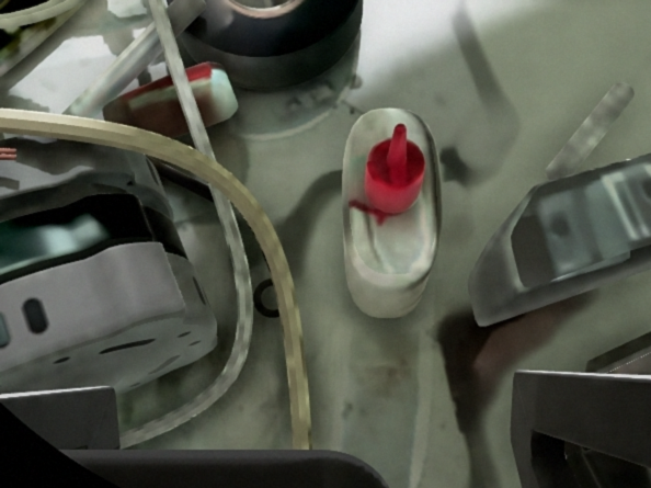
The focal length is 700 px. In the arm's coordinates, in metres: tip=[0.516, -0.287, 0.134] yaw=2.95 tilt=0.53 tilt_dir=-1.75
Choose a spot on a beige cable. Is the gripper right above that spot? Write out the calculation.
Beige cable: pixel (50, 121)
Going straight down, the gripper lands at: (331, 440)
Error right in the picture ~ -0.067 m
Error up in the picture ~ 0.073 m
Picture right, in the arm's axes = (cos(yaw), sin(yaw)) = (cos(2.95), sin(2.95)) = (-0.982, 0.190)
Picture up, in the arm's axes = (-sin(yaw), cos(yaw)) = (-0.190, -0.982)
Move = error right * picture right + error up * picture up = -0.067 * (-0.982, 0.190) + 0.073 * (-0.190, -0.982) = (0.052, -0.084) m
New position = tip + move = (0.516, -0.287) + (0.052, -0.084) = (0.568, -0.371) m
Distance to move = sqrt(0.052**2 + (-0.084)**2) = 0.099 m
Lined up (within 0.02 m)? 0.099 >= 0.02, so no
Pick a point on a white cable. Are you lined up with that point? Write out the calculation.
White cable: pixel (182, 412)
Going straight down, the gripper lands at: (331, 440)
Error right in the picture ~ -0.050 m
Error up in the picture ~ 0.009 m
Picture right, in the arm's axes = (cos(yaw), sin(yaw)) = (cos(2.95), sin(2.95)) = (-0.982, 0.190)
Picture up, in the arm's axes = (-sin(yaw), cos(yaw)) = (-0.190, -0.982)
Move = error right * picture right + error up * picture up = -0.050 * (-0.982, 0.190) + 0.009 * (-0.190, -0.982) = (0.047, -0.018) m
New position = tip + move = (0.516, -0.287) + (0.047, -0.018) = (0.563, -0.305) m
Distance to move = sqrt(0.047**2 + (-0.018)**2) = 0.050 m
Lined up (within 0.02 m)? 0.050 >= 0.02, so no
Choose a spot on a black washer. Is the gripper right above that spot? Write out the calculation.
Black washer: pixel (272, 313)
Going straight down, the gripper lands at: (331, 440)
Error right in the picture ~ -0.022 m
Error up in the picture ~ 0.045 m
Picture right, in the arm's axes = (cos(yaw), sin(yaw)) = (cos(2.95), sin(2.95)) = (-0.982, 0.190)
Picture up, in the arm's axes = (-sin(yaw), cos(yaw)) = (-0.190, -0.982)
Move = error right * picture right + error up * picture up = -0.022 * (-0.982, 0.190) + 0.045 * (-0.190, -0.982) = (0.013, -0.048) m
New position = tip + move = (0.516, -0.287) + (0.013, -0.048) = (0.529, -0.335) m
Distance to move = sqrt(0.013**2 + (-0.048)**2) = 0.050 m
Lined up (within 0.02 m)? 0.050 >= 0.02, so no
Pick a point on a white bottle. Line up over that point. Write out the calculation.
White bottle: pixel (395, 283)
Going straight down, the gripper lands at: (331, 440)
Error right in the picture ~ 0.019 m
Error up in the picture ~ 0.042 m
Picture right, in the arm's axes = (cos(yaw), sin(yaw)) = (cos(2.95), sin(2.95)) = (-0.982, 0.190)
Picture up, in the arm's axes = (-sin(yaw), cos(yaw)) = (-0.190, -0.982)
Move = error right * picture right + error up * picture up = 0.019 * (-0.982, 0.190) + 0.042 * (-0.190, -0.982) = (-0.027, -0.038) m
New position = tip + move = (0.516, -0.287) + (-0.027, -0.038) = (0.489, -0.325) m
Distance to move = sqrt((-0.027)**2 + (-0.038)**2) = 0.047 m
Lined up to begin with (within 0.02 m)? 0.047 >= 0.02, so no
